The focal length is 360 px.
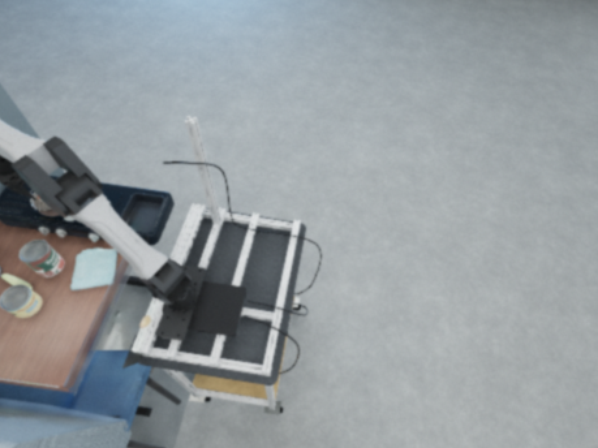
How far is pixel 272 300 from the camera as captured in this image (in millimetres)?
1018

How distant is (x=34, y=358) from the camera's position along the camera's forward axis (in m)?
0.872

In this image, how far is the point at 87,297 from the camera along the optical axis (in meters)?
0.965

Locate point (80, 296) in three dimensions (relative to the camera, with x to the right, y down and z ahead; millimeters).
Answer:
(-574, 189, 966)

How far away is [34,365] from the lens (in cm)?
86.4

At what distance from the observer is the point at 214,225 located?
3.627 feet

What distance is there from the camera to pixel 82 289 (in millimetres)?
976

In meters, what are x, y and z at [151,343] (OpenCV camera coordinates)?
(-0.368, 0.294, 0.902)

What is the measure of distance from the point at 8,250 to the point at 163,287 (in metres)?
0.537

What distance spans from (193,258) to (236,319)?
260mm

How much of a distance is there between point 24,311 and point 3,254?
0.742 ft

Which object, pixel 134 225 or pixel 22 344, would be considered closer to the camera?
pixel 22 344

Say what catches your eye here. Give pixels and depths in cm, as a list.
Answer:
- tomato sauce can [41, 255]: 94.4 cm
- light blue towel [91, 272]: 99.6 cm

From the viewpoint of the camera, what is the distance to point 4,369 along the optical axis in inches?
33.74

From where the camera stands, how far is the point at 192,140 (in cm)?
83.8

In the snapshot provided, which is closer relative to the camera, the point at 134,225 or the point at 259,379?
the point at 259,379

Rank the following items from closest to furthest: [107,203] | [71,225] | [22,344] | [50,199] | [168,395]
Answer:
[50,199] < [107,203] < [22,344] < [71,225] < [168,395]

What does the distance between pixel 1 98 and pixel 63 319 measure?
0.656m
